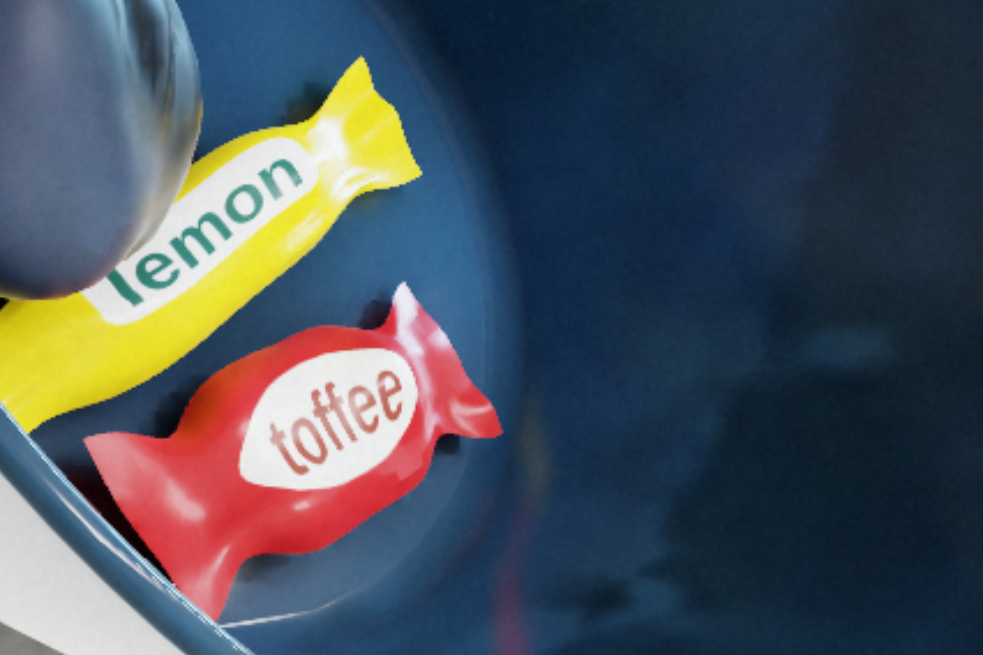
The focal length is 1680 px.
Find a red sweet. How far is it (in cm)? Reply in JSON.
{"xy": [197, 497], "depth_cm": 17.8}
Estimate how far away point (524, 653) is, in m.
0.185
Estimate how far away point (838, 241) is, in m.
0.216
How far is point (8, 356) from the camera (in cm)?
16.9
